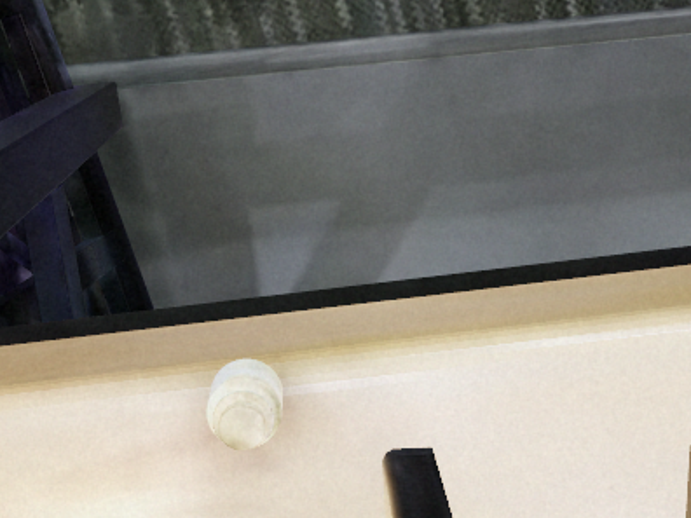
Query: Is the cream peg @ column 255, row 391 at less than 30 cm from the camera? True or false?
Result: True.
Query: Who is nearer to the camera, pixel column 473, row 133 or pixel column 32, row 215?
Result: Pixel column 32, row 215.
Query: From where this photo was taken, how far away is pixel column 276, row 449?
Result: 23.1 cm.
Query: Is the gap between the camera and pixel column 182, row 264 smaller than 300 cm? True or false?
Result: True.
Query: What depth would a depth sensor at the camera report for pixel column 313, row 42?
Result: 118.1 cm.
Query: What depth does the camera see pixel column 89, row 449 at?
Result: 23.0 cm.
